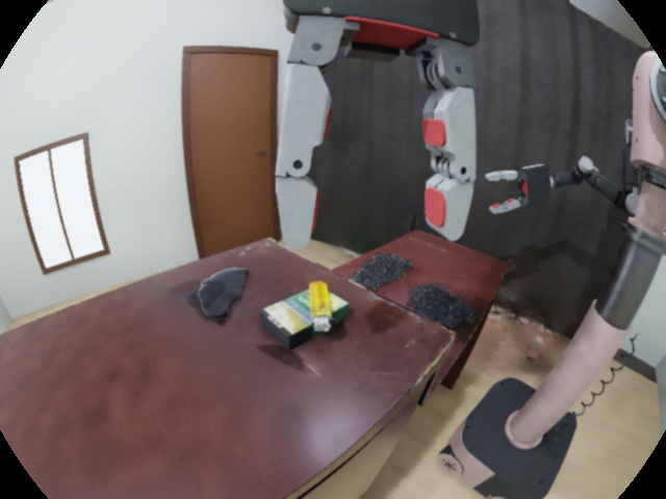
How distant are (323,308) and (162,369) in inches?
8.15

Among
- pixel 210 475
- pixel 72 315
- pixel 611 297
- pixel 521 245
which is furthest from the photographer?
pixel 521 245

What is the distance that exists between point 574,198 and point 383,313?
1742mm

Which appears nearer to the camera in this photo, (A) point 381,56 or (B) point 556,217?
(A) point 381,56

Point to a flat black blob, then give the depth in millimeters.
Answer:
(221, 294), 360 millimeters

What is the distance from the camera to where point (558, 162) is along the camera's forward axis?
115.3cm

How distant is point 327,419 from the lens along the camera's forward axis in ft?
0.661

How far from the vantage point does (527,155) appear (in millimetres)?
1294

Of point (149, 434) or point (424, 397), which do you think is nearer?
point (149, 434)

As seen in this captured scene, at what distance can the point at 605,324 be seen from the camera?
385 millimetres

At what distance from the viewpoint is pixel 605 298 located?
0.405 metres

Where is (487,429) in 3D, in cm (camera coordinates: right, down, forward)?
(59.1, 69.0, 70.6)

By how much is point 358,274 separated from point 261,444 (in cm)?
59.9

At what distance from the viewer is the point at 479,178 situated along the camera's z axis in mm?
1515

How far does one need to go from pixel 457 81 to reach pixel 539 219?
1.773 m

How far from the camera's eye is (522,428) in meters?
0.604

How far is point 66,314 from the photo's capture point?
0.274 m

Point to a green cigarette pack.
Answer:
(296,329)

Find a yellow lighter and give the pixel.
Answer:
(317, 305)

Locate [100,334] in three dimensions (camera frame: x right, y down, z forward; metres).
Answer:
(-0.338, 0.123, 0.258)
